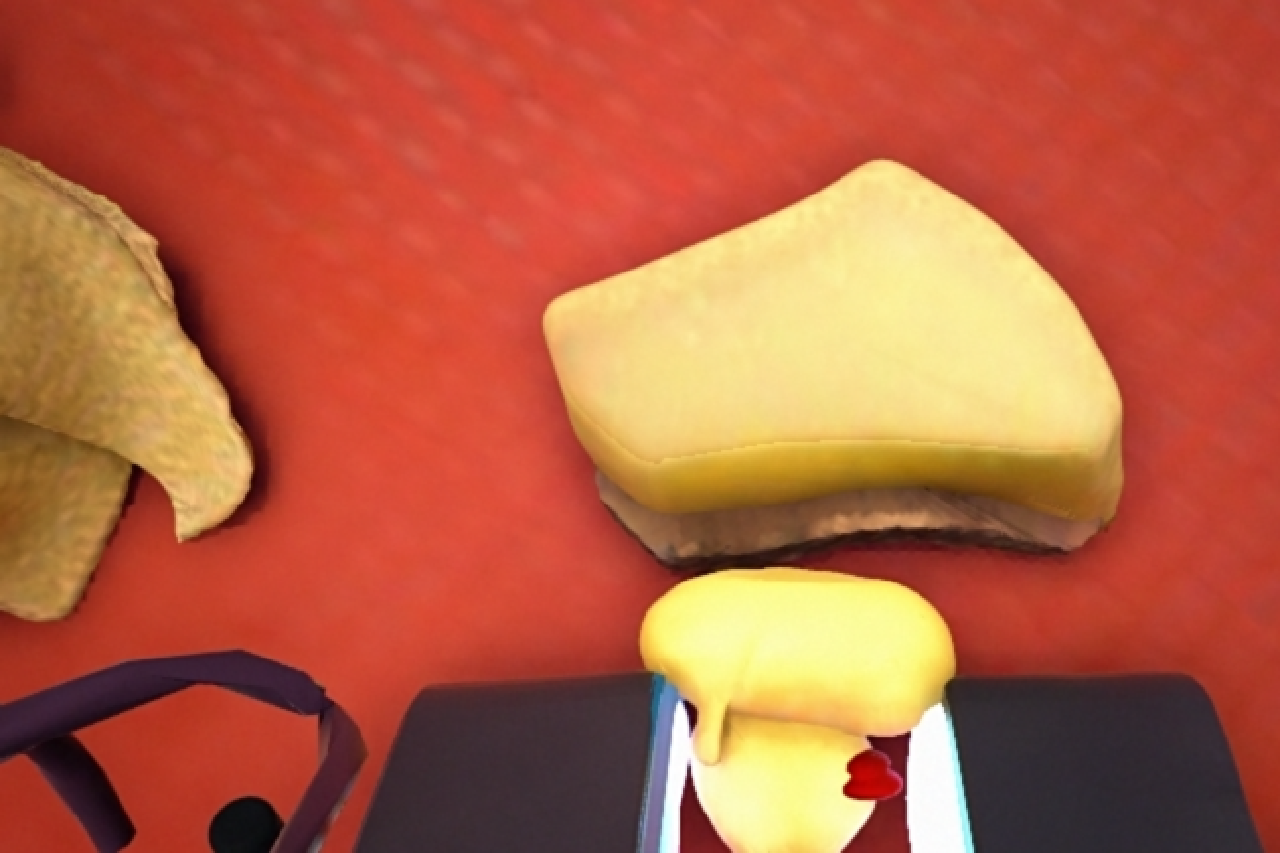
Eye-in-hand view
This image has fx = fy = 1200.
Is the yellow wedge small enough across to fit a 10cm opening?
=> yes
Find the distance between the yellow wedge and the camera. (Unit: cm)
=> Its depth is about 13.0cm.
